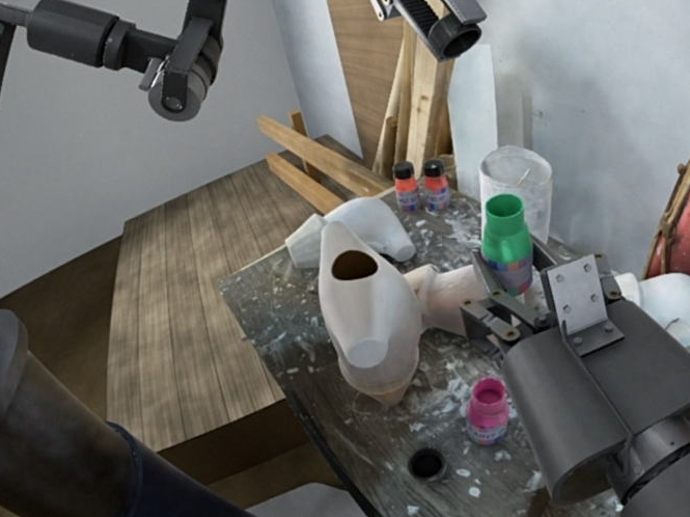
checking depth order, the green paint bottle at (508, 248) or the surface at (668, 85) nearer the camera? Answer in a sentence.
Of the green paint bottle at (508, 248) and the surface at (668, 85), the one in front from the camera's view is the green paint bottle at (508, 248).
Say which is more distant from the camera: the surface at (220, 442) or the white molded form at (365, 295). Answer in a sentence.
When the surface at (220, 442) and the white molded form at (365, 295) are compared by camera distance, the farther is the surface at (220, 442).
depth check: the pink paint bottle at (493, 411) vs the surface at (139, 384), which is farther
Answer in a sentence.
Between the pink paint bottle at (493, 411) and the surface at (139, 384), the more distant from the lens is the surface at (139, 384).
